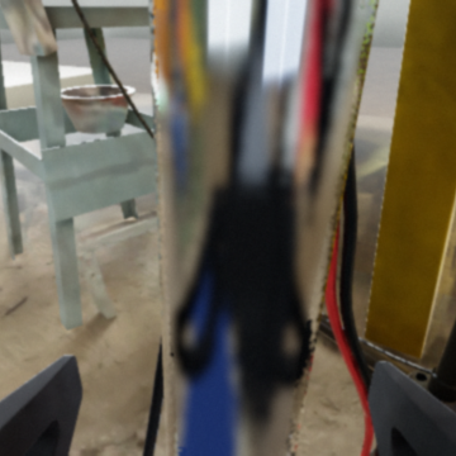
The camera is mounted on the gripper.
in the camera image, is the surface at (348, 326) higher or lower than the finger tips Higher
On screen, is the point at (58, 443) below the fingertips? Yes
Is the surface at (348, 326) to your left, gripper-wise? No
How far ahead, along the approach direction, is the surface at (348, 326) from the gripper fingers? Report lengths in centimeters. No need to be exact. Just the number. 10
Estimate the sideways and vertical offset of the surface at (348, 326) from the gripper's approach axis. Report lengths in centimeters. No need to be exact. 7 right, then 7 down
